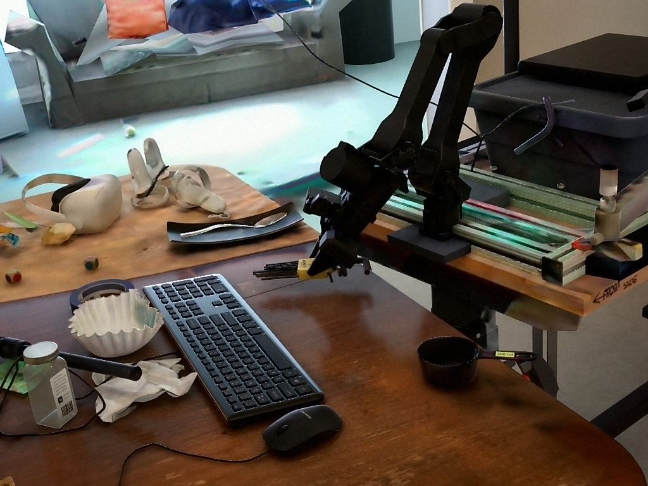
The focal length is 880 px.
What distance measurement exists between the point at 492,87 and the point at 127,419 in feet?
3.21

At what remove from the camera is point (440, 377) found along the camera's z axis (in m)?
1.16

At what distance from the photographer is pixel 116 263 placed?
1647 mm

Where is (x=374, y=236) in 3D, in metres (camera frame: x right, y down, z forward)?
(0.096, -0.011, 1.665)

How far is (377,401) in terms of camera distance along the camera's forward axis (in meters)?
1.16

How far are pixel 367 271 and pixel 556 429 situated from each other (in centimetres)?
47.4

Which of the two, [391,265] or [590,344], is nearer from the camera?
[391,265]

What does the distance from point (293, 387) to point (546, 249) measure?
0.48 m

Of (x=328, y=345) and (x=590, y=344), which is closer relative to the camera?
(x=328, y=345)

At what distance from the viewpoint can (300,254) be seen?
5.338 feet

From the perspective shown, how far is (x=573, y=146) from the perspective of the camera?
1.55 meters

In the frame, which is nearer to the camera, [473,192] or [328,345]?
[328,345]

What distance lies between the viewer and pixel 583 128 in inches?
58.68

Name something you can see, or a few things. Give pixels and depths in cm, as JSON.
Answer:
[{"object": "white vr headset", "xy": [104, 198], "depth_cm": 177.7}, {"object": "black computer mouse", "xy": [318, 429], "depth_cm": 107.8}, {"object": "white crumpled paper towel", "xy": [153, 373], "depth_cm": 123.6}, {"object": "clear container", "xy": [60, 398], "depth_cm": 116.1}, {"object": "black keyboard", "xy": [220, 321], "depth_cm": 136.7}, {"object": "vr controllers", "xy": [183, 195], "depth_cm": 184.0}]

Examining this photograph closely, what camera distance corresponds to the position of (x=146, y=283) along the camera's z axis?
1.57m

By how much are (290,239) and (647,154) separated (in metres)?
0.66

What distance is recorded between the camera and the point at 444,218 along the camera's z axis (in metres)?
1.50

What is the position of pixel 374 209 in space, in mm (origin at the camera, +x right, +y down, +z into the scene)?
(82, -55, 1414)
